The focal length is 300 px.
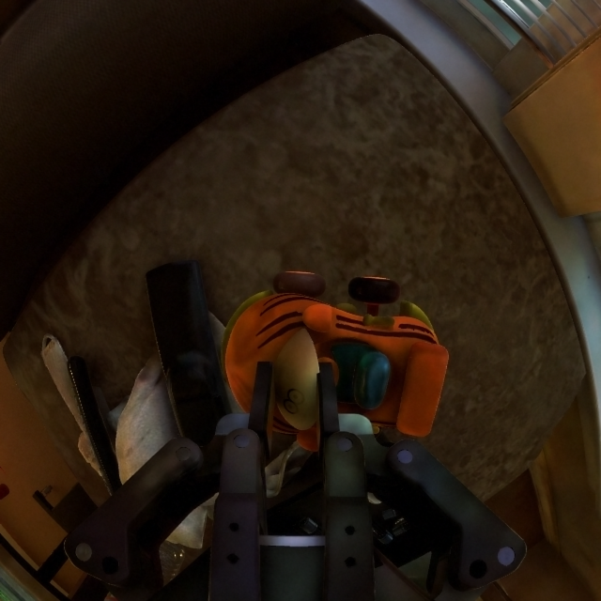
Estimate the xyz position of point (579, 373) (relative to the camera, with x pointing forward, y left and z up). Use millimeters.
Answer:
(247, -342, -89)

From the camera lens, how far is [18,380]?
280mm

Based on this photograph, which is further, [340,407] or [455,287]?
[455,287]

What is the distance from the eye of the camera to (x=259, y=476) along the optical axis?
7.8cm

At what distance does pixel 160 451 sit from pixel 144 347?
0.694ft

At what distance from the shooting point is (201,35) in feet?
0.511

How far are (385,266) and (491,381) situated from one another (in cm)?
16.4

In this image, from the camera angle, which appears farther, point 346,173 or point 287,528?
point 287,528

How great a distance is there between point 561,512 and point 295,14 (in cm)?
158.1

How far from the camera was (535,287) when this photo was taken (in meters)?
0.242

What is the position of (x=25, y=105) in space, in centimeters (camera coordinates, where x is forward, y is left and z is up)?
(11.8, 19.8, 14.0)

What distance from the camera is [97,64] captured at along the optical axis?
0.425 feet

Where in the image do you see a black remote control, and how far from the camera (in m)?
(95, 439), 0.230 m

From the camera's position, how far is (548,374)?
24.9cm

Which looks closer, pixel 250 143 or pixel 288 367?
pixel 288 367

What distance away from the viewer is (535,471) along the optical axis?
79.1cm

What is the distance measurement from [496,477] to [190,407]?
0.351 m

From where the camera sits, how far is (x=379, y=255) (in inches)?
9.70
